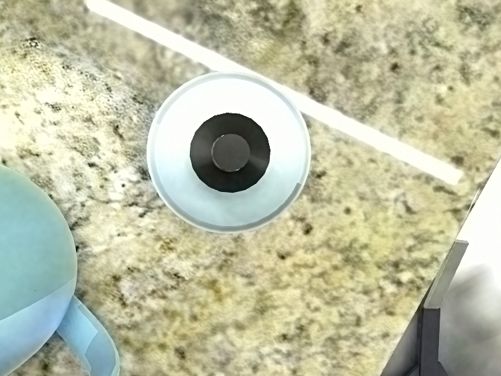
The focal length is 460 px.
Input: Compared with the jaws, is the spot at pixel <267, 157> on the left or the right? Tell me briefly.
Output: Looks like right.
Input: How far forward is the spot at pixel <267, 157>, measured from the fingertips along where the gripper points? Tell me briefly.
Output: Around 2.4 inches to go.
